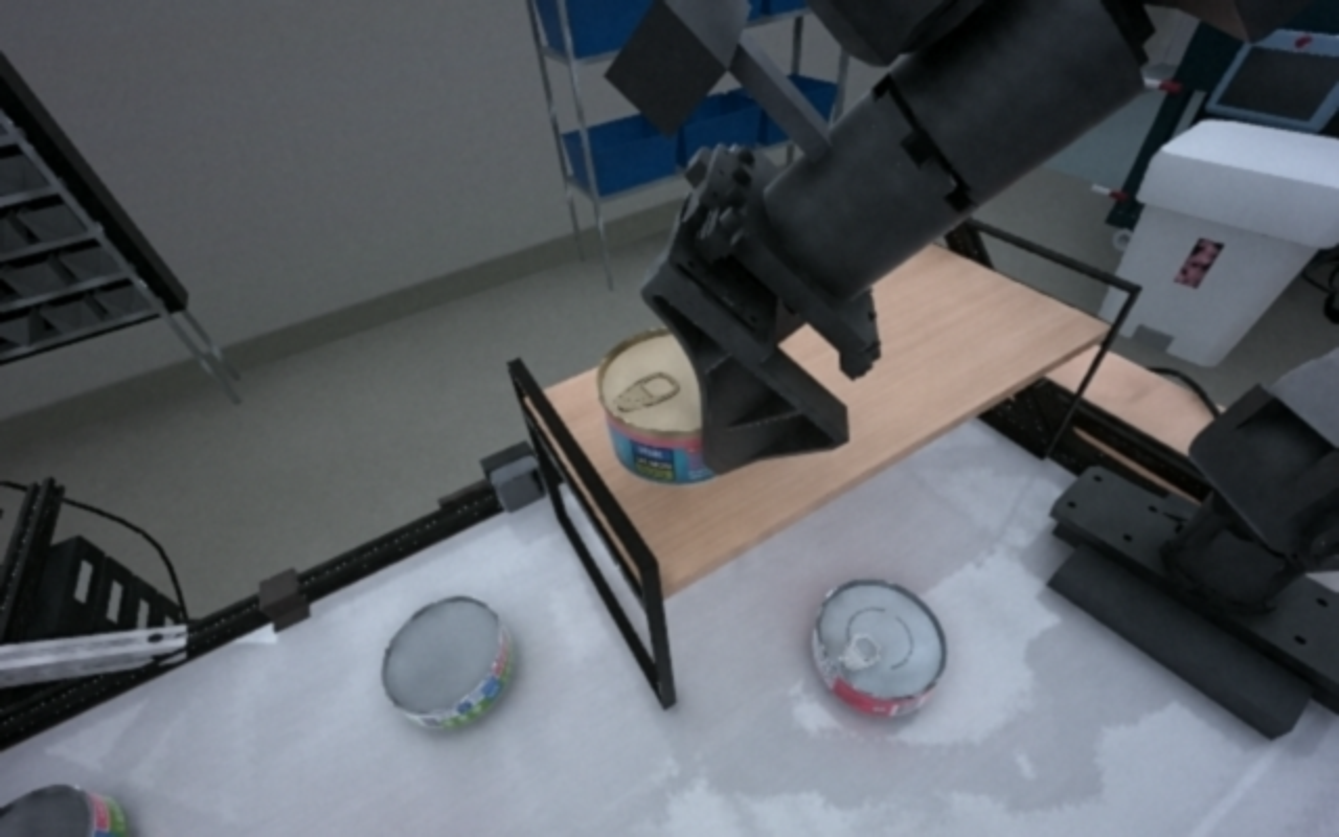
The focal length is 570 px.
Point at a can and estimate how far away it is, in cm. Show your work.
Location: (865, 697)
Edge pixels: (849, 705), (906, 590)
Size in the image = sqrt((906 - 849)**2 + (705 - 590)**2) = 128 px
True size ~ 9.0 cm
Distance = focal length * true size / size in the image = 570 * 9.0 / 128 = 40.1 cm
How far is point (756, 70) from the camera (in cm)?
18.4
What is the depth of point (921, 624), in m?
0.40
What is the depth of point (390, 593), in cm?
48.4
